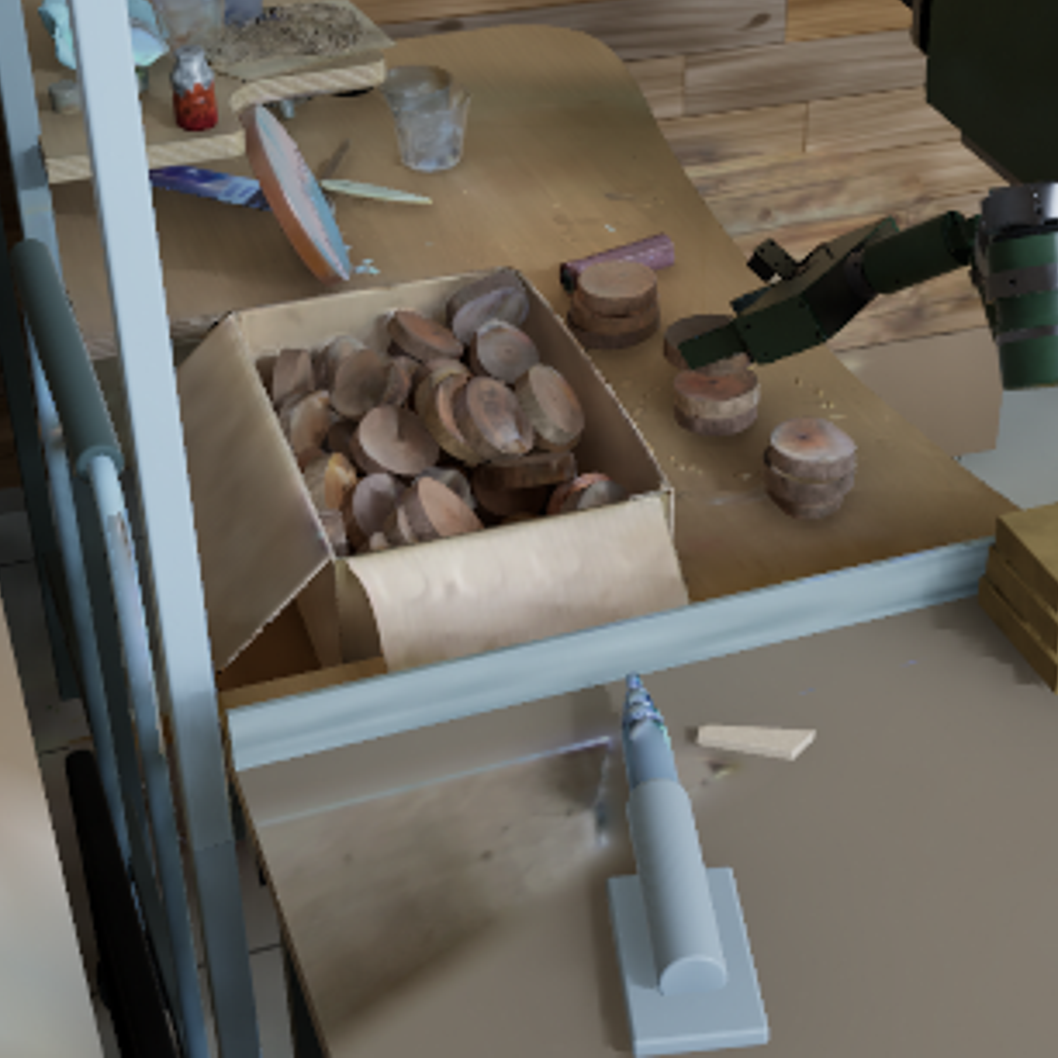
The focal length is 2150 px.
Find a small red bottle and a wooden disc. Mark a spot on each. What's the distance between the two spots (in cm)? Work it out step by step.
Small red bottle: at (195, 95), depth: about 185.2 cm
Wooden disc: at (624, 295), depth: about 189.3 cm
Difference across the image: about 40.6 cm
Depth difference = 189.3 - 185.2 = 4.1 cm
Distance = sqrt(difference across the image^2 + depth difference^2) = sqrt(40.6^2 + 4.1^2) = 40.8 cm
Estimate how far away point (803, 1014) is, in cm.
111.0
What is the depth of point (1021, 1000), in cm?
112.2
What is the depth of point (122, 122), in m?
1.15
